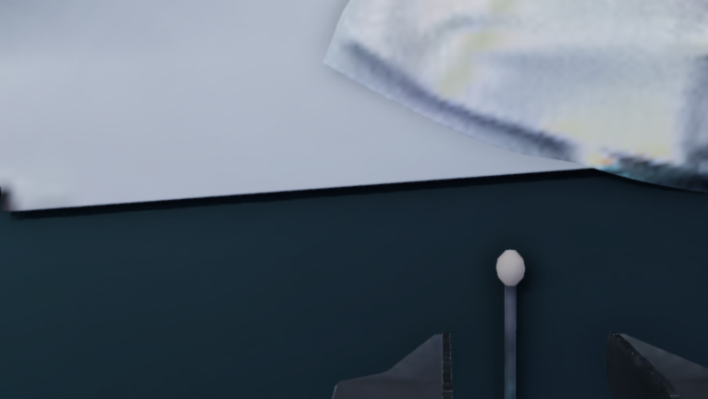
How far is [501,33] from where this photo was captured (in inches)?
6.80

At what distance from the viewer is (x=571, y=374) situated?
18.9cm

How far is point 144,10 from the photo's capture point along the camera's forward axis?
191 mm

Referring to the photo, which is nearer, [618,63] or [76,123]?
[618,63]

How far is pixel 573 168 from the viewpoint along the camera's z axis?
184 millimetres

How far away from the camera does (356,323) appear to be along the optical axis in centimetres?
19.3

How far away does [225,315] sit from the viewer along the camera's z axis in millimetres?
195

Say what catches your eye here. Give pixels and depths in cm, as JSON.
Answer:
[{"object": "thin round-tipped rod", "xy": [510, 272], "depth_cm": 18.4}]

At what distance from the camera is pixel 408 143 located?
18.7 centimetres

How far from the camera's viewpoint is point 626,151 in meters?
0.180

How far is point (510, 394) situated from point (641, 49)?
0.072 m

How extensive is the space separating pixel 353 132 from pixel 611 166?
0.052 meters

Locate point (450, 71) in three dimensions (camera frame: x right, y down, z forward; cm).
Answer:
(1.8, -2.4, 17.7)

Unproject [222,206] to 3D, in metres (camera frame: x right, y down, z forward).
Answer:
(-0.027, 0.001, 0.195)

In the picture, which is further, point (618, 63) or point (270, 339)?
point (270, 339)

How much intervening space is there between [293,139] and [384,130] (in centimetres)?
1.8

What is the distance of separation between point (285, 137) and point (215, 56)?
0.069ft
